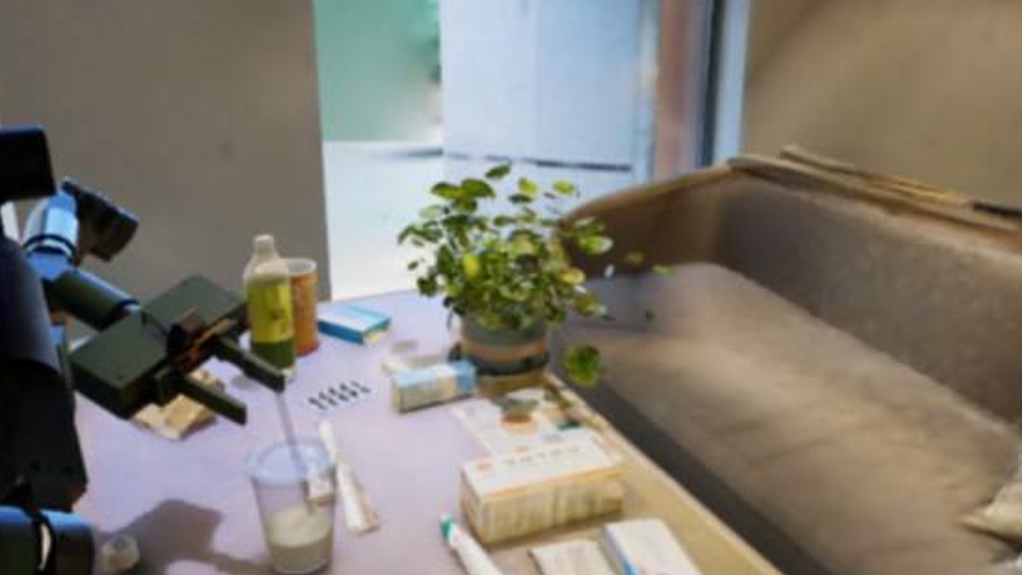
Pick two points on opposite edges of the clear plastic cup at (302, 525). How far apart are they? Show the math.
True span ≈ 6.6 cm
Edge pixels: (262, 532), (334, 520)
Span in the image = sqrt((334 - 262)^2 + (532 - 520)^2) = 73 px
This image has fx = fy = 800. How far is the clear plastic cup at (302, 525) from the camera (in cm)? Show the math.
Depth = focal length * true span / span in the image = 800 * 6.6 / 73 = 72.3 cm
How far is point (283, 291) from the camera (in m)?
1.112
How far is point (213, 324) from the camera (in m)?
0.785
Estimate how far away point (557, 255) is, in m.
1.044
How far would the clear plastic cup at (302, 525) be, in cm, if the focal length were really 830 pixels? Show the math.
Depth = focal length * true span / span in the image = 830 * 6.6 / 73 = 75.0 cm
